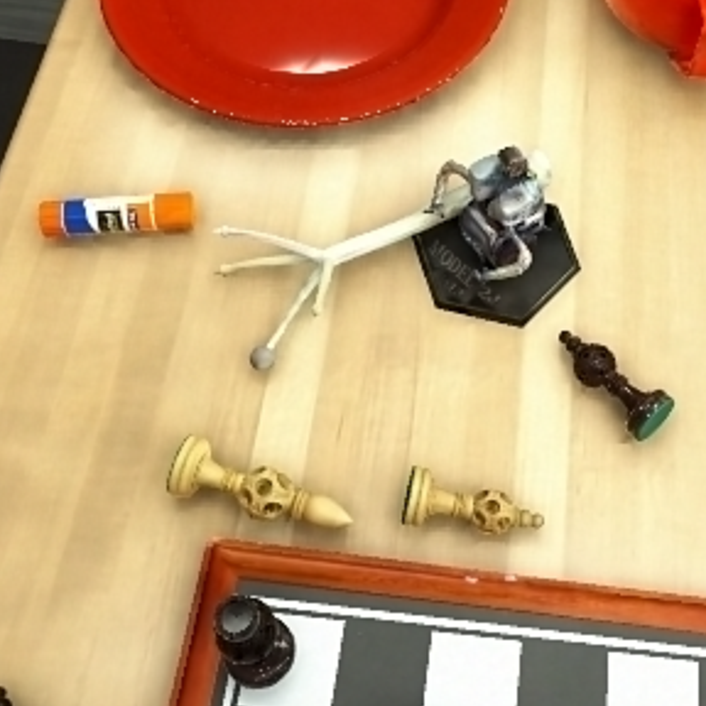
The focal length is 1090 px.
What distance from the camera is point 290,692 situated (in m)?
0.491

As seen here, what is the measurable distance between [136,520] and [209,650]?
0.080m

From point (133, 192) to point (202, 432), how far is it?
0.507 ft

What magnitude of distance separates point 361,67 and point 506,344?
0.673 ft

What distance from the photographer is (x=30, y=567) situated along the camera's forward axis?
542 mm

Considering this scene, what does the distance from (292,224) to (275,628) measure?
0.808 ft

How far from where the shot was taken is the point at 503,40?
67.3 centimetres

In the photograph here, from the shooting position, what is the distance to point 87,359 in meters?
0.588

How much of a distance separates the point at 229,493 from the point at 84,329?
0.128 metres

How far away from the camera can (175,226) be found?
611mm

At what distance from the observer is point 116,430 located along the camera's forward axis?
0.570 meters

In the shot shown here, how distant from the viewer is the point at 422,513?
520mm

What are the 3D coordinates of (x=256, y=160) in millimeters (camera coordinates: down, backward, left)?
(-113, -639, 56)

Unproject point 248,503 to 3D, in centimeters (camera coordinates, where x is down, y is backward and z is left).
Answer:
(7.0, -53.1, 4.8)

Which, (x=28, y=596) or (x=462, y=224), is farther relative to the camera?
(x=462, y=224)

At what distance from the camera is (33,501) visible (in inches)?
21.90

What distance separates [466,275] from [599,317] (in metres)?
0.076

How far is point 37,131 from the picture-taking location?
655 millimetres

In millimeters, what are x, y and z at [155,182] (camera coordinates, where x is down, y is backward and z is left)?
(-98, -635, 112)
